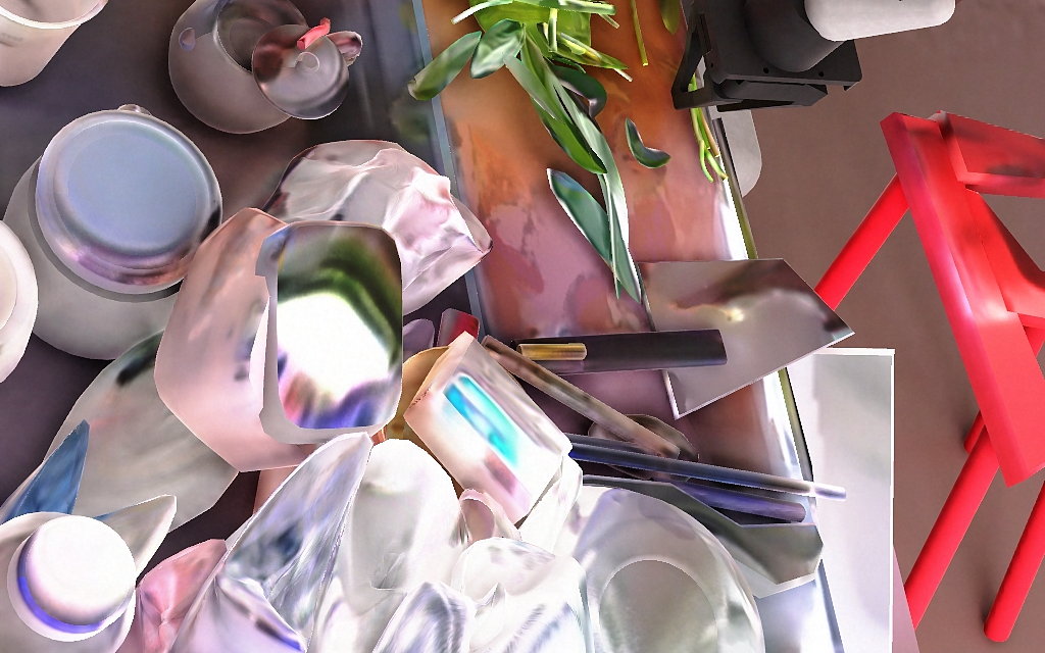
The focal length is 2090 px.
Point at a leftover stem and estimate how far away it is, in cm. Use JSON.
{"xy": [703, 141], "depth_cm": 132.0}
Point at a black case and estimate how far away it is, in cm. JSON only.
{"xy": [654, 352], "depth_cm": 124.1}
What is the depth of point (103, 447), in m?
1.038
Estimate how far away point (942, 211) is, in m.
1.848
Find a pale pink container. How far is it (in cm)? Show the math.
Location: (224, 367)
Endpoints: (209, 233), (248, 471)
Apparent size = sqrt((248 - 209)^2 + (471 - 233)^2) = 241 px
Physical size: about 12.0 cm
Depth = focal length * physical size / apparent size = 2090 * 12.0 / 241 = 104.1 cm
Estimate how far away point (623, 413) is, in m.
1.229
